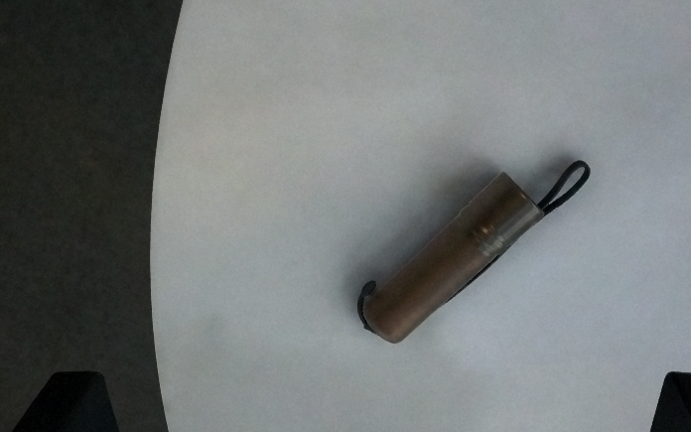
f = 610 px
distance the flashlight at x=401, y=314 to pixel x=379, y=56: 4.4 in
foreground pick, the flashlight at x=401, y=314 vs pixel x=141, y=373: the flashlight at x=401, y=314
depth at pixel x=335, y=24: 10.3 in
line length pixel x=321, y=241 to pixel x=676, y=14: 7.3 in
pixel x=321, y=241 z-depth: 11.4 in
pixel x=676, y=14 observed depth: 10.0 in
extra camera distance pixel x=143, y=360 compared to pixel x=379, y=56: 34.9 in
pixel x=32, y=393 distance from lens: 46.2 in
